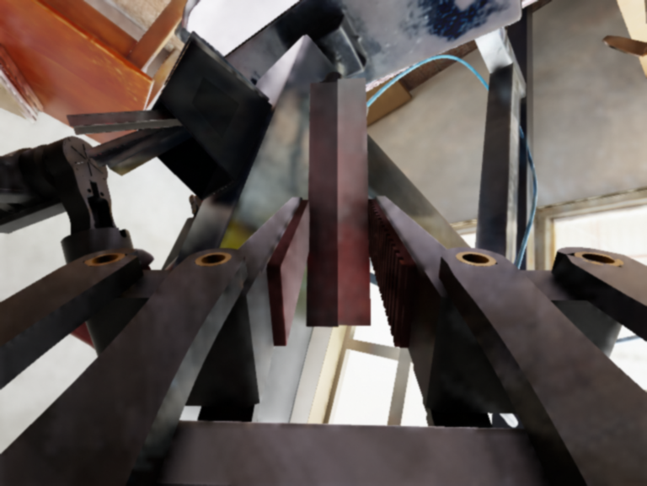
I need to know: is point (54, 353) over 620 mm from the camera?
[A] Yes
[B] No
A
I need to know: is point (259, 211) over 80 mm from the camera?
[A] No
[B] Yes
B
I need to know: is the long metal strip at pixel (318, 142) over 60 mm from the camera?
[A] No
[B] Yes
B
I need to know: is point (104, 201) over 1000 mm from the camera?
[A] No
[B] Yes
A
